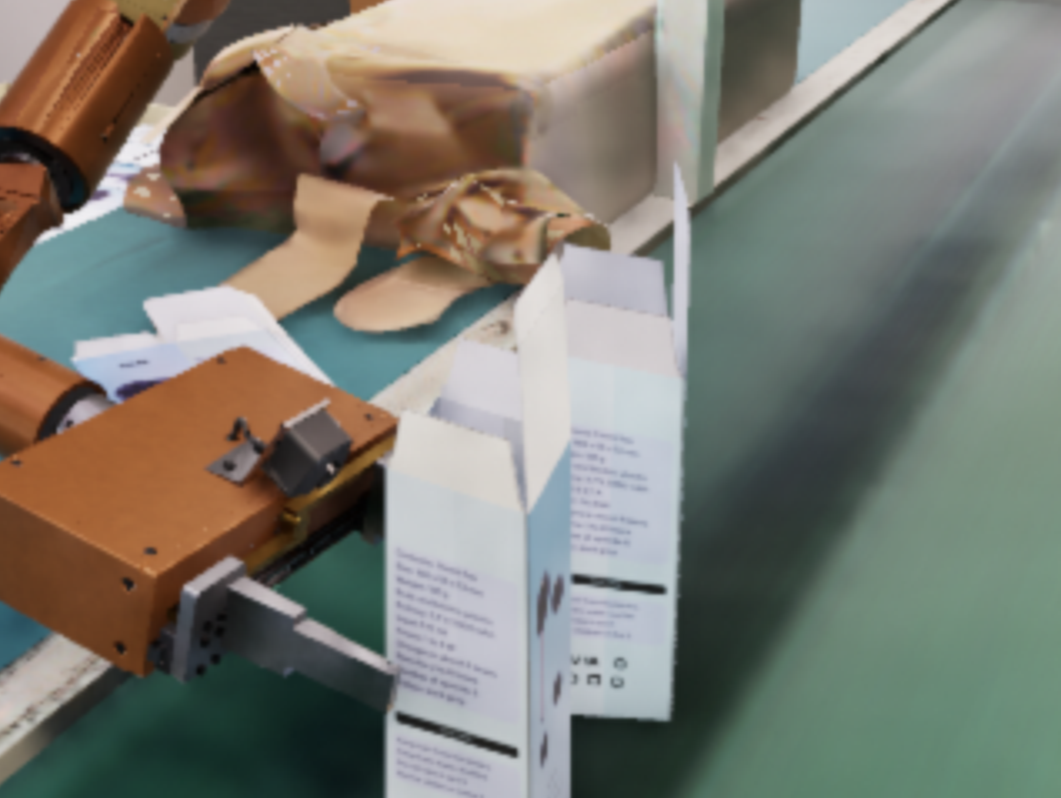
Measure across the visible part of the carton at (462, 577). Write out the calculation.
Actual size ≈ 6.6 cm
Edge pixels: (387, 577), (569, 577)
Size in pixels = 569 - 387 = 182 px
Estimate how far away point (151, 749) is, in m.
0.702
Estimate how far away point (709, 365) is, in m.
1.077
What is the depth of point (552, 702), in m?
0.625
